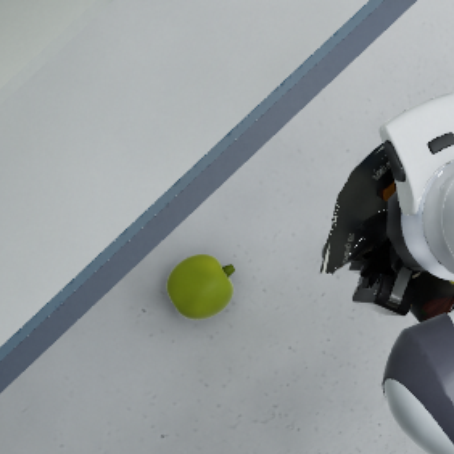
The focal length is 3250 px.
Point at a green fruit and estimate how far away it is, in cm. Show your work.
Position in the image: (198, 274)
Edges: (166, 285), (233, 289)
Size in the image = sqrt((233 - 166)^2 + (289 - 285)^2) = 67 px
Physical size ≈ 6.2 cm
Depth = focal length * physical size / size in the image = 3250 * 6.2 / 67 = 300.7 cm
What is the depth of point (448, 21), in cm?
308.6
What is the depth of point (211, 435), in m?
2.983
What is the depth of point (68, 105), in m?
2.390
